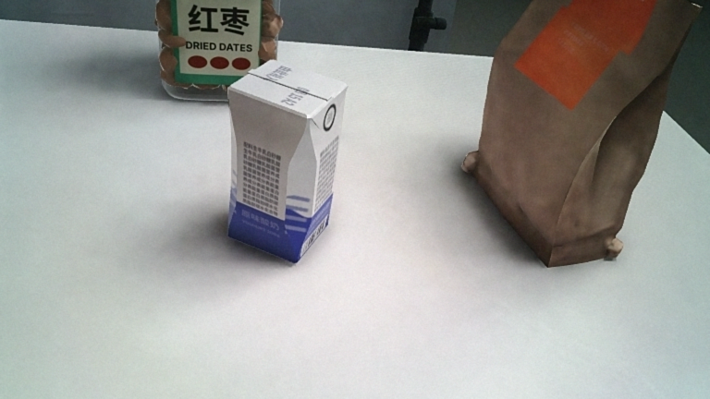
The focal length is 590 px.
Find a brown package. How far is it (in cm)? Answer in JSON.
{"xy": [553, 116], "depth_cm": 34.3}
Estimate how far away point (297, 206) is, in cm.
31.1
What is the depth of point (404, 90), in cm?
52.9
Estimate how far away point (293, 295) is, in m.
0.318
